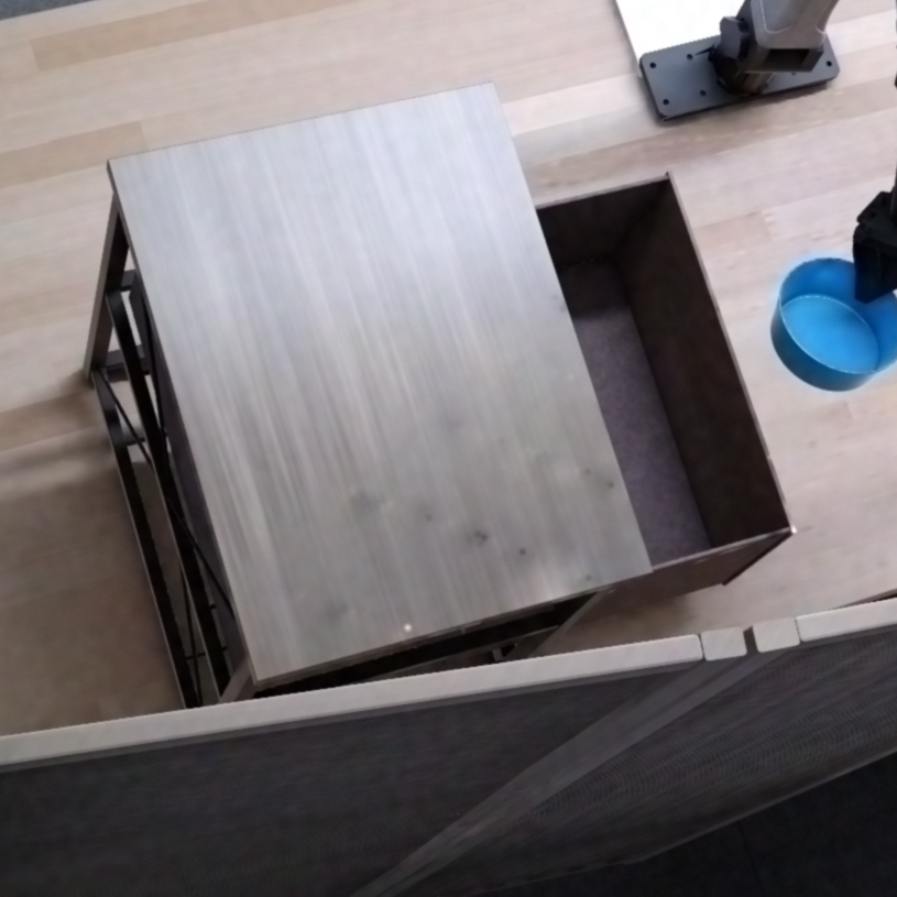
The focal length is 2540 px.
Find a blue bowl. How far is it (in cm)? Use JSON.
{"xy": [817, 297], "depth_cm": 217.4}
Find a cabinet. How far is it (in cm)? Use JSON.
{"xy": [386, 384], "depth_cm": 186.5}
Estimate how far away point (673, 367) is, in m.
2.331
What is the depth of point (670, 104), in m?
2.492
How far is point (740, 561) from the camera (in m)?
2.245
